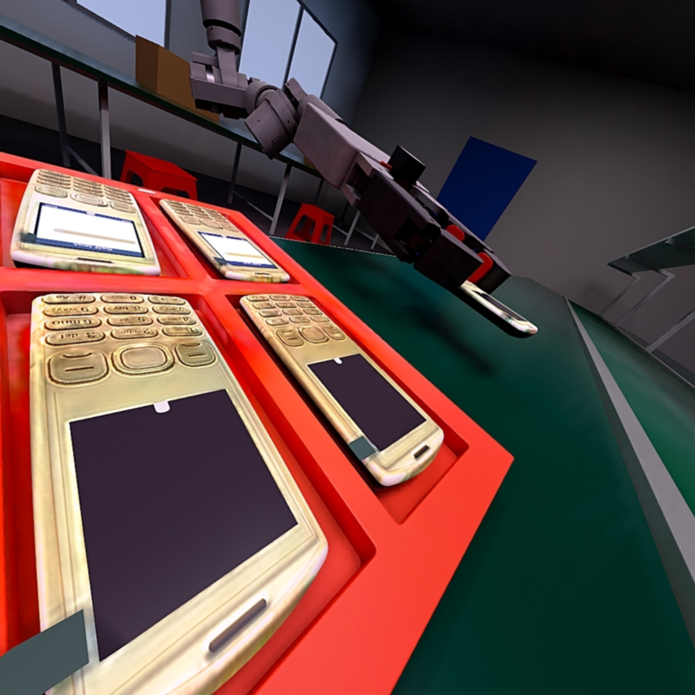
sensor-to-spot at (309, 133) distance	13 in.
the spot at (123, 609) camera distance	2 in.
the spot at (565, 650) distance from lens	4 in.
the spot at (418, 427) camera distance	5 in.
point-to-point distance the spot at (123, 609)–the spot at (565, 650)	6 in.
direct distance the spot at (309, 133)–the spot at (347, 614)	16 in.
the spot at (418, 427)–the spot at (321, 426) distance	2 in.
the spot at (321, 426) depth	4 in.
